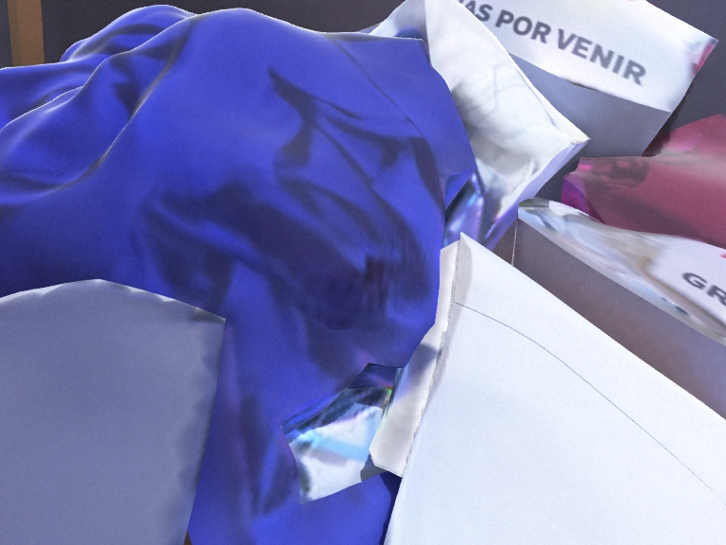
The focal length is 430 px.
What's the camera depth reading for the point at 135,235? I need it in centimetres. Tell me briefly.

The camera is 15.0 centimeters from the point at 135,235.

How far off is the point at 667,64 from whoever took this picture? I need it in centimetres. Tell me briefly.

It's roughly 28.3 centimeters from the lens.

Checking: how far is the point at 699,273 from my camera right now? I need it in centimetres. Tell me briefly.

Maybe 22.4 centimeters.

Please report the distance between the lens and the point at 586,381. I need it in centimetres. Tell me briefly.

It's roughly 15.7 centimeters from the lens.

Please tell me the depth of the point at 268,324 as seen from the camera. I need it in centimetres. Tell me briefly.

The point at 268,324 sits about 15.2 centimeters away.

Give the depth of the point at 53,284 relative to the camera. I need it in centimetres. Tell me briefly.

Maybe 14.7 centimeters.

